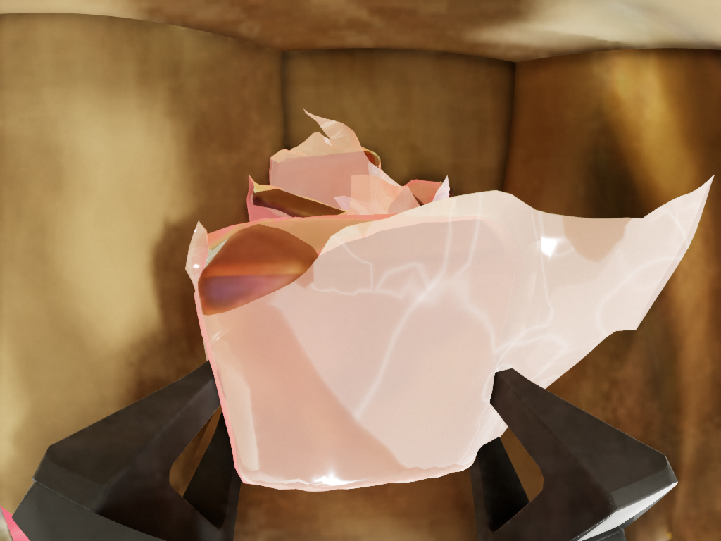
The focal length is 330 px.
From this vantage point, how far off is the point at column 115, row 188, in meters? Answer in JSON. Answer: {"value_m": 0.075}
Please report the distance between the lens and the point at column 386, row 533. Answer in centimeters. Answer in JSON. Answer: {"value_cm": 9.5}
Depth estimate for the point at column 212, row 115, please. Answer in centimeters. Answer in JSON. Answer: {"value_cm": 12.3}
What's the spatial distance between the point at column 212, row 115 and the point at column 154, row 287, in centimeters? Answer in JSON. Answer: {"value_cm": 7.6}
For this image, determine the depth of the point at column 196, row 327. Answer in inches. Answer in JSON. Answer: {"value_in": 4.9}
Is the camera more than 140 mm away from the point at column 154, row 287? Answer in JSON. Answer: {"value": false}
